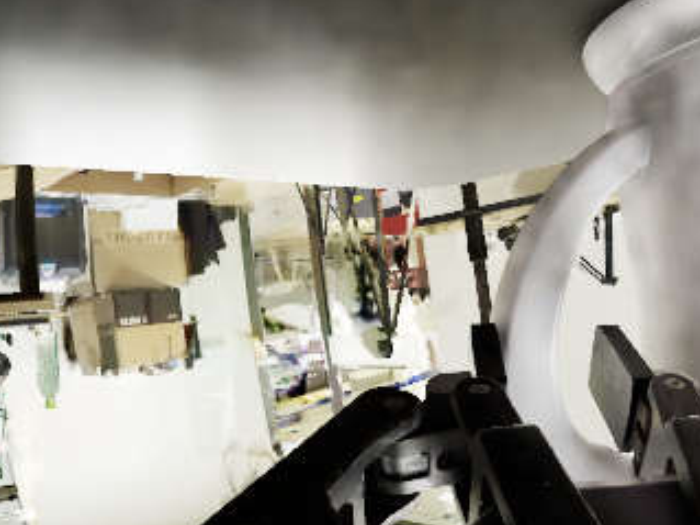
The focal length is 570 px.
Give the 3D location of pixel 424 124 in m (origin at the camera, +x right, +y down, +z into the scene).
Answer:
(0.037, -0.069, 0.280)

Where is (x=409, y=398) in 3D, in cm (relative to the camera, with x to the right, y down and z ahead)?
(1.2, 2.8, 11.7)

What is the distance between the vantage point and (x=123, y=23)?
5.32 inches

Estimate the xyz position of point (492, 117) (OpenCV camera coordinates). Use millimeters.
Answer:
(72, -74, 279)

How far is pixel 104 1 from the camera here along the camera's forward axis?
0.400 ft

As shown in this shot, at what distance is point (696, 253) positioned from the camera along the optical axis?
0.447 ft

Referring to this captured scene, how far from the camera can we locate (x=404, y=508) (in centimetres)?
11.7

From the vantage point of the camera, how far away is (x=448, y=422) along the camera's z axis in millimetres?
117

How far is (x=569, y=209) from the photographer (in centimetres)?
15.2

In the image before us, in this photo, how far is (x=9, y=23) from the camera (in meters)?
0.121

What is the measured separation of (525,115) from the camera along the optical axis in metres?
0.280

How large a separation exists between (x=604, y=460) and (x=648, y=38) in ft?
0.418

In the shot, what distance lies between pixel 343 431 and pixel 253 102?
149 millimetres

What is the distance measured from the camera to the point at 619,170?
0.497 ft
